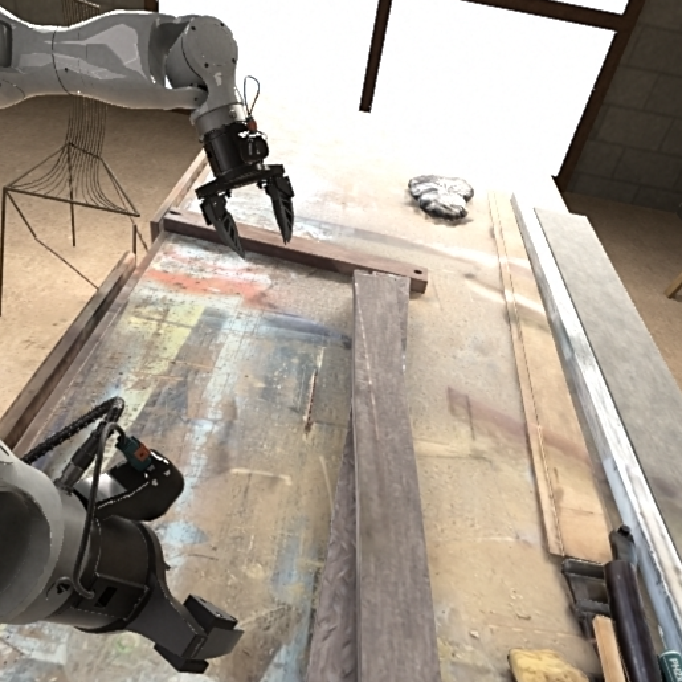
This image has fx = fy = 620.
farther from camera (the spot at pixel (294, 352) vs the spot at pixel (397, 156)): The spot at pixel (397, 156)
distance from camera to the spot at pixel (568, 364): 43.0 inches
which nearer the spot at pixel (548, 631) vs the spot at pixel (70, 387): The spot at pixel (548, 631)
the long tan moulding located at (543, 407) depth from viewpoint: 38.0 inches
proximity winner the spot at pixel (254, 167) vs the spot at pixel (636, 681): The spot at pixel (636, 681)
